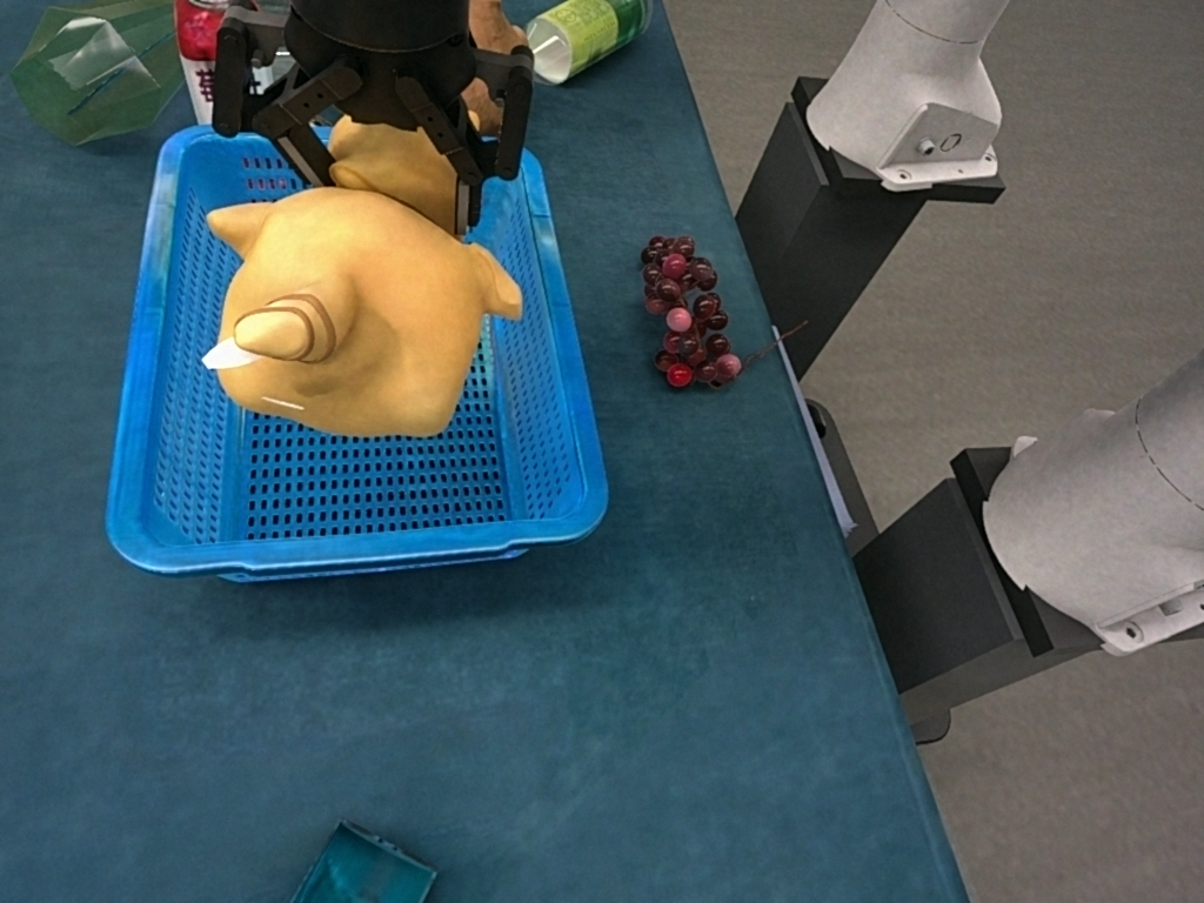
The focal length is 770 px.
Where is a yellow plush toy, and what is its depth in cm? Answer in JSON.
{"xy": [336, 354], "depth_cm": 35.4}
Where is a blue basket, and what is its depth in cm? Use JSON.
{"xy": [156, 543], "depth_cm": 38.8}
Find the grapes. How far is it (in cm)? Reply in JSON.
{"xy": [662, 288], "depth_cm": 61.3}
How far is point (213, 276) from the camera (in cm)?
55.4
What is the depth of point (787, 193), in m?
0.905
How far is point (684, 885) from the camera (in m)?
0.453
